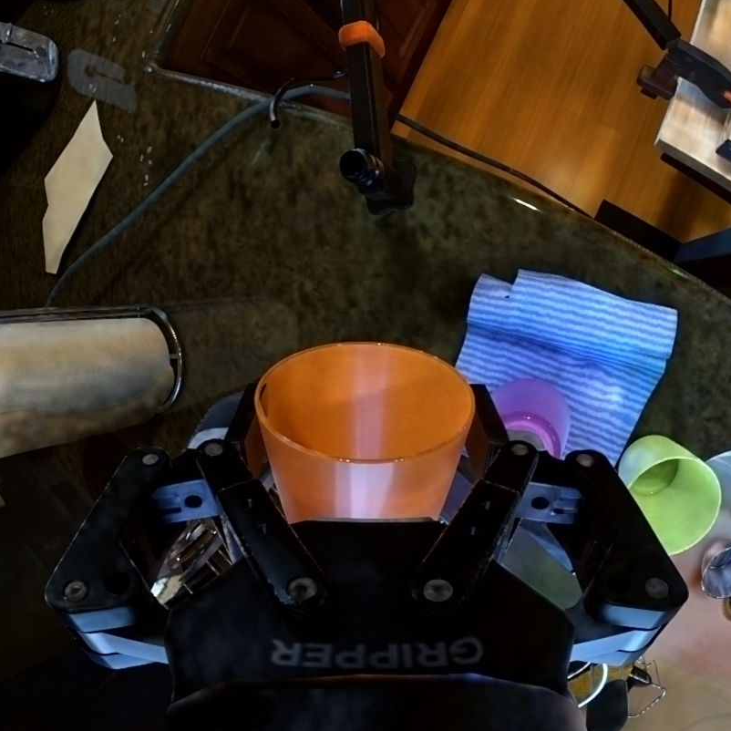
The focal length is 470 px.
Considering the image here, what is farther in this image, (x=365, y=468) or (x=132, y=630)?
(x=365, y=468)

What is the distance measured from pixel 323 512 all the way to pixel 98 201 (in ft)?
1.912

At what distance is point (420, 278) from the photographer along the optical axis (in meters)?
0.388

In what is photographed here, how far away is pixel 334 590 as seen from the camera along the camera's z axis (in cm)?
9.0

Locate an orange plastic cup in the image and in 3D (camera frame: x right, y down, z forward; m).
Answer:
(325, 409), at (-0.017, 0.019, 0.201)

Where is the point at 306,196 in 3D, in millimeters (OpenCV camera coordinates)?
(-55, -159, 416)

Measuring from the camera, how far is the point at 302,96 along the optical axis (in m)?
0.810

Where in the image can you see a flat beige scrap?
(87, 172)

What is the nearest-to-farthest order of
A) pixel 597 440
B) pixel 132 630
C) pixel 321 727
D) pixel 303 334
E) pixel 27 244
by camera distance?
pixel 321 727 → pixel 132 630 → pixel 597 440 → pixel 303 334 → pixel 27 244

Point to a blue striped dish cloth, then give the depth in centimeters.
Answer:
(519, 327), 33.2 centimeters

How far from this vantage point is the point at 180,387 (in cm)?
50.7

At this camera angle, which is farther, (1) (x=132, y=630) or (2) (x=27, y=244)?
(2) (x=27, y=244)

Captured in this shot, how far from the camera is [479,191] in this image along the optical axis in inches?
14.07

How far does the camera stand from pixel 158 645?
0.079 m

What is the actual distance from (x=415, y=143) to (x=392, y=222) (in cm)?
7.6

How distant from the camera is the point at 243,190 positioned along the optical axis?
17.37 inches

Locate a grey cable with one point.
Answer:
[234, 122]

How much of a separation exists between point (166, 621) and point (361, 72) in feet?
0.949

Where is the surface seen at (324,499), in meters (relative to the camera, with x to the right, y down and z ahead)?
(-0.013, 0.042, 0.142)

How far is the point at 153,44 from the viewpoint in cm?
47.0

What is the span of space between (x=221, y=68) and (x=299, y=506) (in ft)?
2.331
